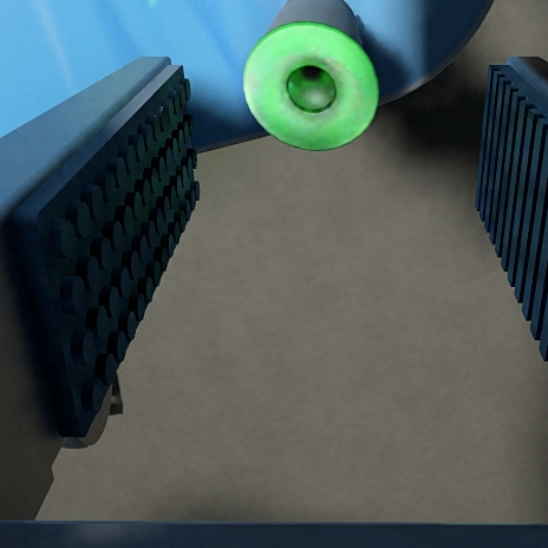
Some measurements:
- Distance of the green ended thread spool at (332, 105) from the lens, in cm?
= 11.1
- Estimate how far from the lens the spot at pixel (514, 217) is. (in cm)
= 9.0
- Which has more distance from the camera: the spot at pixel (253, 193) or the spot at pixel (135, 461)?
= spot at pixel (135, 461)
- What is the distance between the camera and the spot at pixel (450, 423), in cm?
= 88.5
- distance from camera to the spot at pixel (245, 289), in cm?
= 82.6
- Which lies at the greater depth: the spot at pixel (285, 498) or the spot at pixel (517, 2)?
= spot at pixel (285, 498)
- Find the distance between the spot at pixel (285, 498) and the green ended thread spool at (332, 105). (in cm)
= 90.9
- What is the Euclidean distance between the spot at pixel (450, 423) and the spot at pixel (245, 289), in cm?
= 30.8
